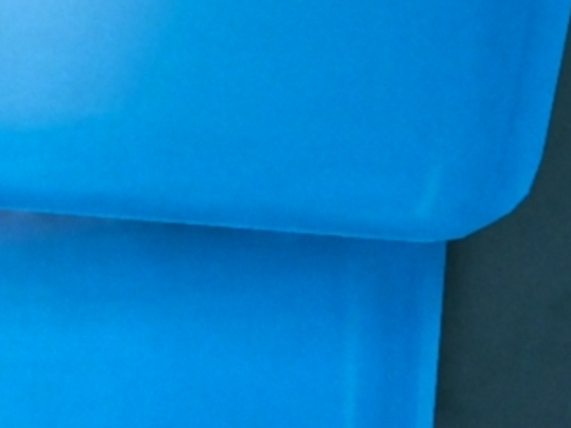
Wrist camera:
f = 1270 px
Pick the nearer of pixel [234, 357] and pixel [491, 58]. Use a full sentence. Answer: Looking at pixel [234, 357] and pixel [491, 58], what sits nearer the lens is pixel [491, 58].
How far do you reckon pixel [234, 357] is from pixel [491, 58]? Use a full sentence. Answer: distance from pixel [234, 357] to pixel [491, 58] is roughly 2.0 inches
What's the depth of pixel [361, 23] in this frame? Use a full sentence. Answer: The range from the camera to pixel [361, 23] is 4.2 inches.
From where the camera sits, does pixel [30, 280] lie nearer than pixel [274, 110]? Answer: No
